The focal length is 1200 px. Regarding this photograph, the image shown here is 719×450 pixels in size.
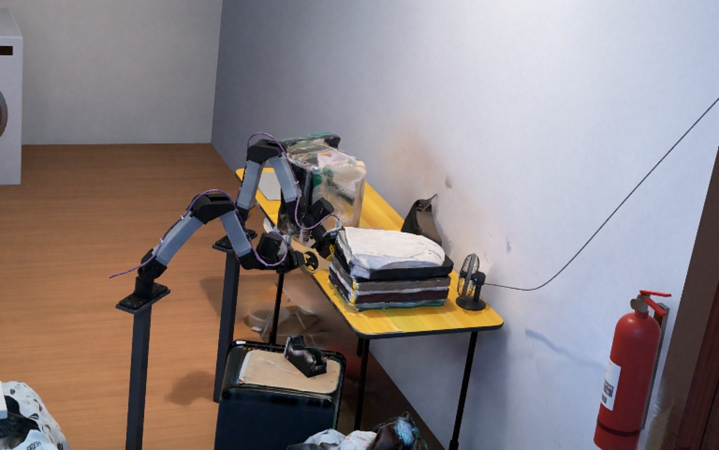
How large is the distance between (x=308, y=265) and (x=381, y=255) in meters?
0.315

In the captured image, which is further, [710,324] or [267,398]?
[267,398]

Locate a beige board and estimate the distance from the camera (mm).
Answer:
[270, 375], 3956 mm

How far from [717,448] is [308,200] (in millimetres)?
2039

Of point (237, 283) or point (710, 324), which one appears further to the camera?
point (237, 283)

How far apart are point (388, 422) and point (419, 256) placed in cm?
62.8

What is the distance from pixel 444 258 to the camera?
4.226m

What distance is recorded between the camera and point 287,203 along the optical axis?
14.507 feet

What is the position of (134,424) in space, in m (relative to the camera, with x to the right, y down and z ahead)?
(-0.790, 0.698, 4.213)

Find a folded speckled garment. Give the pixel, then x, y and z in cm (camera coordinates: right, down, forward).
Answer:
[441,282], at (28.8, 20.3, 422.5)

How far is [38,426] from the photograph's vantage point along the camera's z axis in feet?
12.990

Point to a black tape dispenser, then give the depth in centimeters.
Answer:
(315, 358), 401.2 centimeters

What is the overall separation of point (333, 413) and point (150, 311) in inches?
28.41

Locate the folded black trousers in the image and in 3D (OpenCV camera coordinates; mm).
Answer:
[373, 274], at (46, 167, 4086)

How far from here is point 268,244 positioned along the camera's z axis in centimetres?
410.4

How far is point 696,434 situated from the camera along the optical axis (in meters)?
2.991

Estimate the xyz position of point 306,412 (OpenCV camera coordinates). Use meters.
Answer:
(-0.172, 0.610, 3.903)

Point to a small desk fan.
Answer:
(468, 303)

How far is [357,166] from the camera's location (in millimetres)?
4601

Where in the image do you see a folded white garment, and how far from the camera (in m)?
[404,253], 4.166 m

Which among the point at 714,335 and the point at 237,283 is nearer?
the point at 714,335

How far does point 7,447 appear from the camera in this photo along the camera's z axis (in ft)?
12.462

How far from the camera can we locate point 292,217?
4.602 m
